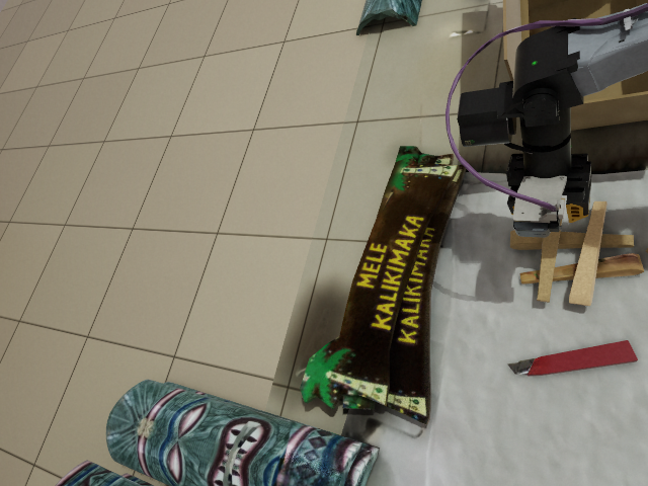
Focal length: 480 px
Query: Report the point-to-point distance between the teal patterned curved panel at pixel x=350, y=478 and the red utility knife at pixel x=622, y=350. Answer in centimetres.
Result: Approximately 43.9 cm.
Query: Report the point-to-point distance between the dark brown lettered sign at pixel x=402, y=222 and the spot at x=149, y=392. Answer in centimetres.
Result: Approximately 59.7 cm.
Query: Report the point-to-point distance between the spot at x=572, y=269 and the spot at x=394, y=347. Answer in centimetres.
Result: Approximately 31.3 cm.
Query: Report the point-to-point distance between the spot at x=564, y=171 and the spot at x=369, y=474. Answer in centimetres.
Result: Approximately 53.1 cm.
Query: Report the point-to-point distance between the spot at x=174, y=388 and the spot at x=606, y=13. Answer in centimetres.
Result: Approximately 113.4 cm.
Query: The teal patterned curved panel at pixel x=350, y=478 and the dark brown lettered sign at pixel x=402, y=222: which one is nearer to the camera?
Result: The teal patterned curved panel, it seems.
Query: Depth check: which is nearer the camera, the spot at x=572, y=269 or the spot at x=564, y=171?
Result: The spot at x=564, y=171 is the nearer one.
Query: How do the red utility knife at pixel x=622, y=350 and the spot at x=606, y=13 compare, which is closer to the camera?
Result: Looks like the red utility knife at pixel x=622, y=350.
